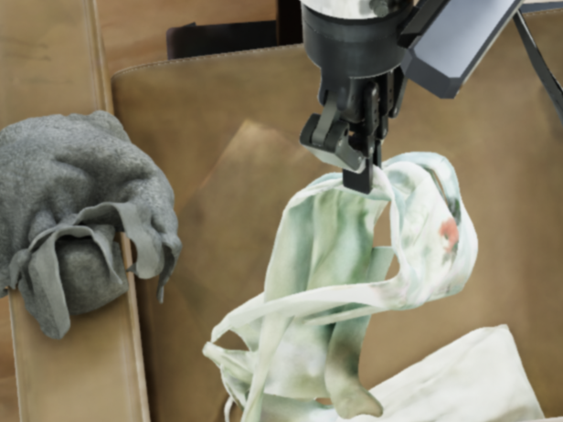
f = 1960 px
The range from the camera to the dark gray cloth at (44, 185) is 1.67 meters.
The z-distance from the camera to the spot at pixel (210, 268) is 1.99 meters.
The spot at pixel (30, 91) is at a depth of 1.81 meters.
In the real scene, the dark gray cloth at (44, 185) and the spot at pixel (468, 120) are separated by 0.54 meters, point to point.
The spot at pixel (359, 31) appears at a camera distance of 1.27 meters.
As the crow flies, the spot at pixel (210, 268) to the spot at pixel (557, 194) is 0.36 meters.
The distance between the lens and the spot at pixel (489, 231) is 1.99 meters.
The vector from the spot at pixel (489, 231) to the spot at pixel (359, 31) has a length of 0.76 meters.
